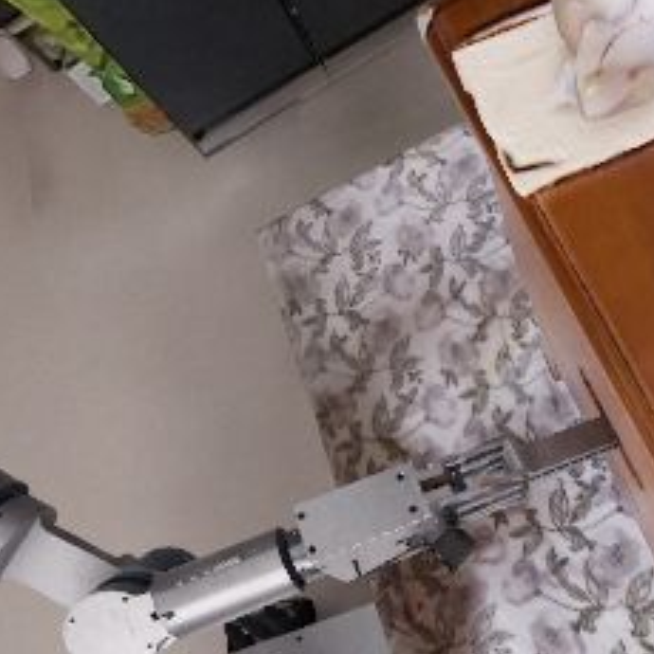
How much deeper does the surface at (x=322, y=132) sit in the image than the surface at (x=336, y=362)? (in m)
0.94 m
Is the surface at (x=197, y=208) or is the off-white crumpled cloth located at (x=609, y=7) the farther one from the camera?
the surface at (x=197, y=208)
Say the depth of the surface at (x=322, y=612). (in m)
1.24 m
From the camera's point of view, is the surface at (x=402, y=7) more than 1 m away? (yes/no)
yes
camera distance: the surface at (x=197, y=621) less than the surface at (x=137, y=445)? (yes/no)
yes
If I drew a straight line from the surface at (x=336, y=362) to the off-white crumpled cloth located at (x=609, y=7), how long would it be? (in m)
0.68 m
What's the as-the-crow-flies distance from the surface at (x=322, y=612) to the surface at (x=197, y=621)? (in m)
0.98 m
